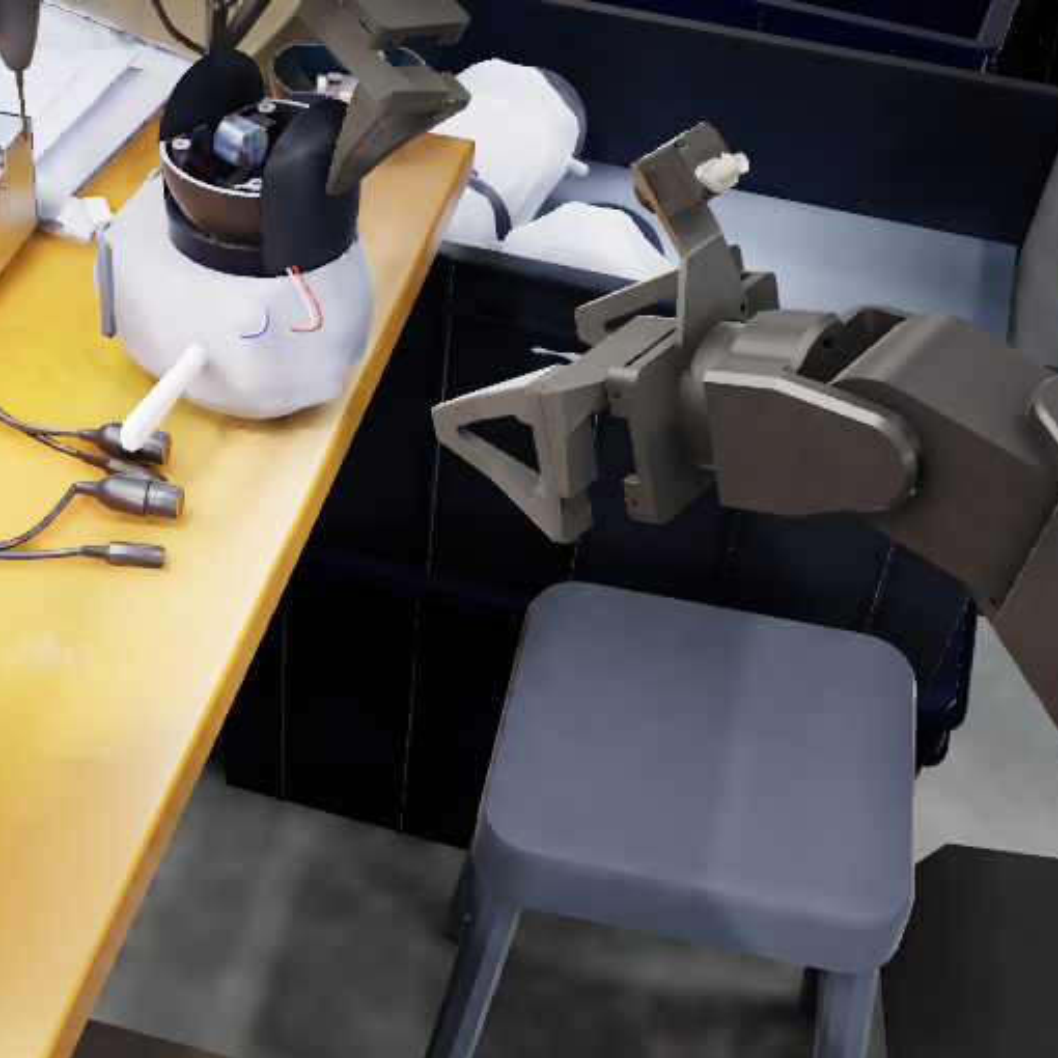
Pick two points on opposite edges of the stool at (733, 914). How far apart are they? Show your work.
Real size: about 27.6 cm
Endpoints: (465, 860), (895, 948)
Size in pixels = sqrt((895 - 465)^2 + (948 - 860)^2) = 439 px
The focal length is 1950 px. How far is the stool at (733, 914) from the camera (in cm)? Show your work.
Distance = focal length * real size / size in pixels = 1950 * 27.6 / 439 = 122.6 cm
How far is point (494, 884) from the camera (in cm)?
125.8
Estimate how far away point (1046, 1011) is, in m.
1.420
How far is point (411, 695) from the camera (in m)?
1.700
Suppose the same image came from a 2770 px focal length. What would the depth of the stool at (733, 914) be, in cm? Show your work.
Distance = focal length * real size / size in pixels = 2770 * 27.6 / 439 = 174.2 cm
